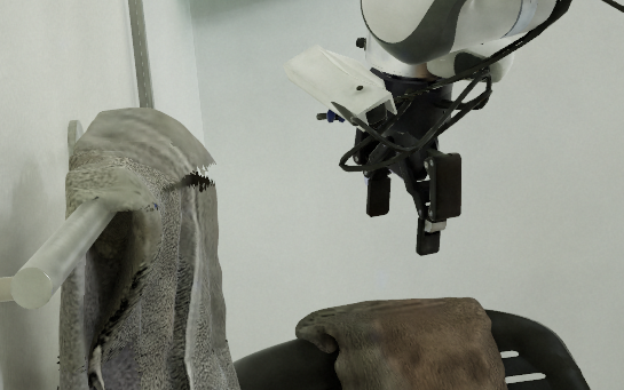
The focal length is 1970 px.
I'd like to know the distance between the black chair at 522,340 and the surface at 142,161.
77 cm.
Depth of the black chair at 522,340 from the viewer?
190 cm.
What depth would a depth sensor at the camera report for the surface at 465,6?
156 cm.
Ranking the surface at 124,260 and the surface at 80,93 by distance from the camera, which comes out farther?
The surface at 80,93.
